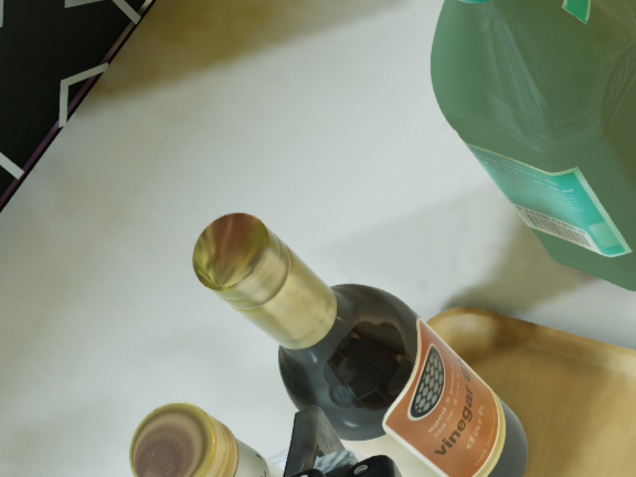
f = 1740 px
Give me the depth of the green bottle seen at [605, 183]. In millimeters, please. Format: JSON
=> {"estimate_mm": 689}
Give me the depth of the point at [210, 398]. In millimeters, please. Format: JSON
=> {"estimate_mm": 856}
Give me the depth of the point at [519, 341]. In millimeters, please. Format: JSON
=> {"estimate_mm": 790}
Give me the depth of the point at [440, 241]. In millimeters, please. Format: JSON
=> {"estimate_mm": 838}
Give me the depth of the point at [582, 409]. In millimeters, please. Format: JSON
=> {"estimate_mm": 768}
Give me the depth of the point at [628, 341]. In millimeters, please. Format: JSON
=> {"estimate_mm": 778}
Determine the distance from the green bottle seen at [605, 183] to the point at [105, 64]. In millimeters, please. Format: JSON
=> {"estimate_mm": 370}
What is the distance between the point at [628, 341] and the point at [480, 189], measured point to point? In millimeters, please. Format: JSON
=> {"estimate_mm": 112}
